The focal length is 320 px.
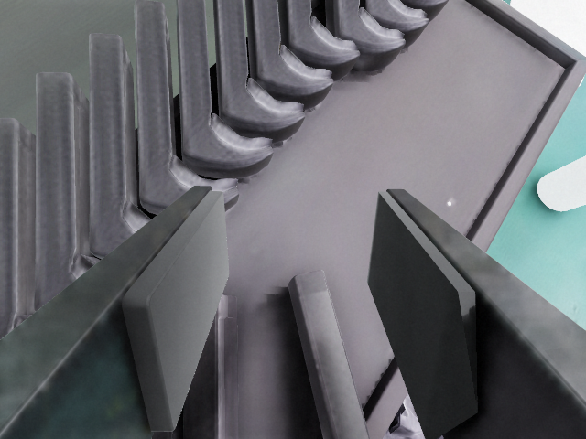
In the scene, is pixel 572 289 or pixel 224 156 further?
pixel 572 289

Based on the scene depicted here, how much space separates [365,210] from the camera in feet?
0.524

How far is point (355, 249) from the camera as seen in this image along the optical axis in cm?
15.3

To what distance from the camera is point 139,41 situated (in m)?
0.133

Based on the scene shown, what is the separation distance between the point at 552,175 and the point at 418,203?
313 mm

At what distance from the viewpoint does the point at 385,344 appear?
142mm

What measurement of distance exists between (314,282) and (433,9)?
0.583 feet

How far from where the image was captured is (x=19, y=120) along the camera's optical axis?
262mm

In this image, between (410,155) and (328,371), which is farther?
(410,155)

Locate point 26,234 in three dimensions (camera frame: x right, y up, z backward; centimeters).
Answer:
(-9.9, -0.6, -11.8)

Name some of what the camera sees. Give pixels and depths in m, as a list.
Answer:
- hooked bar (219, 158): 0.131 m

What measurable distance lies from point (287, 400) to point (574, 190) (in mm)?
297

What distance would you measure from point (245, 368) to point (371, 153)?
121 mm

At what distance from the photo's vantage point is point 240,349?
0.437 feet

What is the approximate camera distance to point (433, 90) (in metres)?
0.189

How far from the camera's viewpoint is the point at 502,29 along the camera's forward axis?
213mm

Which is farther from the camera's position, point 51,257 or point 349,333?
point 349,333

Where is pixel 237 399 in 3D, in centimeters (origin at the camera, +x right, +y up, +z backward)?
(-2.1, -6.9, -12.2)
